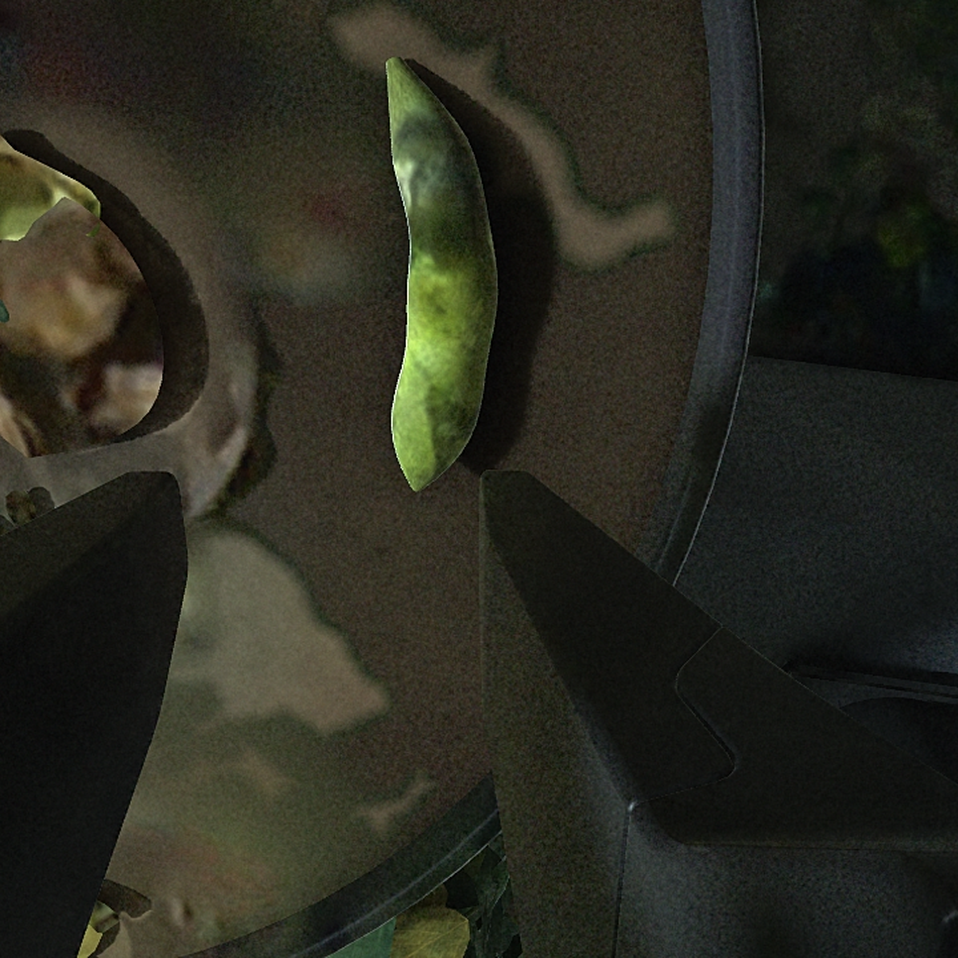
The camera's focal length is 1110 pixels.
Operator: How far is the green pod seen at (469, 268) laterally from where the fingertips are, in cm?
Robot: right by 1.3 cm
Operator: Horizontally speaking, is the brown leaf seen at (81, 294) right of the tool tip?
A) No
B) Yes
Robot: A
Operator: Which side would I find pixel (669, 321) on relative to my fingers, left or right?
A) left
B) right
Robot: B
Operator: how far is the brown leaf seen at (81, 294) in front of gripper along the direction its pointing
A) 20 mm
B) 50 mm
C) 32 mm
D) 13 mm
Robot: B
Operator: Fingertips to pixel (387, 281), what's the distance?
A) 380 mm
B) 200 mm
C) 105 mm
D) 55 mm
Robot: D
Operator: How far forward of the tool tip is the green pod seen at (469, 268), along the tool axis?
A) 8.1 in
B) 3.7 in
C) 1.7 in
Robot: C
